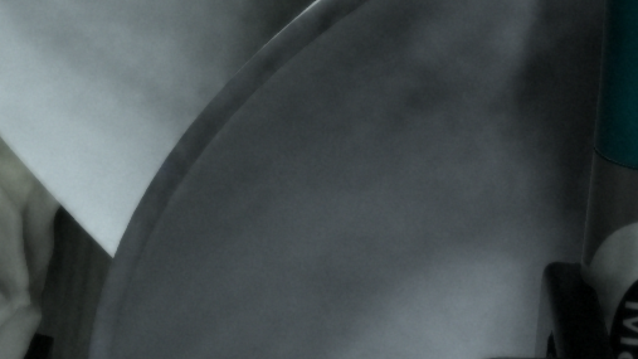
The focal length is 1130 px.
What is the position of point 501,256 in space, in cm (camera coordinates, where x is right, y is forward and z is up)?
(3.3, 20.2, -1.4)

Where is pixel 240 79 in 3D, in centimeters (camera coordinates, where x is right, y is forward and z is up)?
(-0.8, 11.6, 1.0)

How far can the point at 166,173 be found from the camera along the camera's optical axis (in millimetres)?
123

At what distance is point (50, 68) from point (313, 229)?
0.178 feet

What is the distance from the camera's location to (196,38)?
0.638 feet

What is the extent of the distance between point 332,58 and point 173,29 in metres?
0.045

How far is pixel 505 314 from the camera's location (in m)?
0.209

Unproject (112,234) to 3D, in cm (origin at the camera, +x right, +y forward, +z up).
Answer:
(-3.9, 21.8, -1.1)

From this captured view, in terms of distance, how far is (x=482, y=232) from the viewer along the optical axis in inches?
7.88

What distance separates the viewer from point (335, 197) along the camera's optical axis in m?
0.188

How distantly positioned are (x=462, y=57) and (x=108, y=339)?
0.075 metres

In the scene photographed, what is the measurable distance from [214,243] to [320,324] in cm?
4.1

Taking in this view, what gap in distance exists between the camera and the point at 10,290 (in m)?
0.937

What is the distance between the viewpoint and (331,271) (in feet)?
0.642

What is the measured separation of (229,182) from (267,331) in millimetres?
40

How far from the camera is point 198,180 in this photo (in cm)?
13.9

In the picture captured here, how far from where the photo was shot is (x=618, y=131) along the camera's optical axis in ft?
0.479
